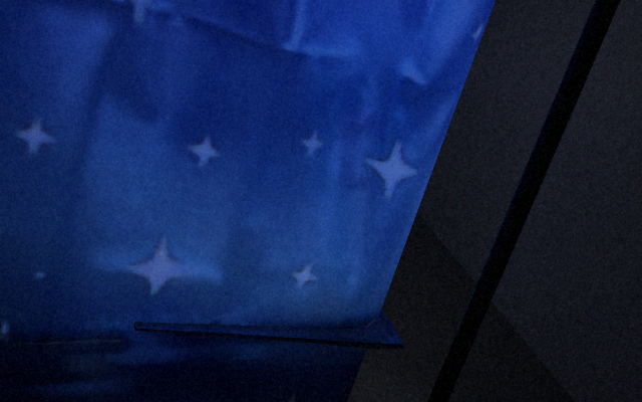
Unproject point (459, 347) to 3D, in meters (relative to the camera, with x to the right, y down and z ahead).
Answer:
(0.160, 0.168, 0.810)

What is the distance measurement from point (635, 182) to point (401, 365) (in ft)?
3.099

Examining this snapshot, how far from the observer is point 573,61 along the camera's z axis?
695mm

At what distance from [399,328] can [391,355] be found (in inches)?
7.54

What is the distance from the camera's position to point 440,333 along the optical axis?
8.231ft

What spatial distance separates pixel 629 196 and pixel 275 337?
5.883ft

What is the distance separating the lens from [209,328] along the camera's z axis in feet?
2.589

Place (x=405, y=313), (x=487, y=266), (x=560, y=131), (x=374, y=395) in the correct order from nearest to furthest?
(x=560, y=131)
(x=487, y=266)
(x=374, y=395)
(x=405, y=313)

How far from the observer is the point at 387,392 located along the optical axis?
208.5 cm

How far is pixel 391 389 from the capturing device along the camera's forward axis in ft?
6.906

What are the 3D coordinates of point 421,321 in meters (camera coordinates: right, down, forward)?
(0.365, 0.434, 2.551)

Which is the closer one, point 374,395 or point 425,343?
point 374,395

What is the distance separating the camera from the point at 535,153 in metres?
0.729

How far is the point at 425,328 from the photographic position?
2.511 metres

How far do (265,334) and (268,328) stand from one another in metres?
0.014

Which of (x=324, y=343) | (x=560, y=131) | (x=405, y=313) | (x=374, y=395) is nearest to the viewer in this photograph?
(x=560, y=131)

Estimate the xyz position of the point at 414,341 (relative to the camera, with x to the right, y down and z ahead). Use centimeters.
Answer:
(32.0, 47.7, 240.5)

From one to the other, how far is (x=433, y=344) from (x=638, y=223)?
76.9 cm

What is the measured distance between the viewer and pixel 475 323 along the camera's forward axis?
797 millimetres

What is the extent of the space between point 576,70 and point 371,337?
391 mm

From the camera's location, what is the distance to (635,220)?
7.283ft

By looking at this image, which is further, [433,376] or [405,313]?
[405,313]

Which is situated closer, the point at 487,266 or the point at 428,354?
the point at 487,266
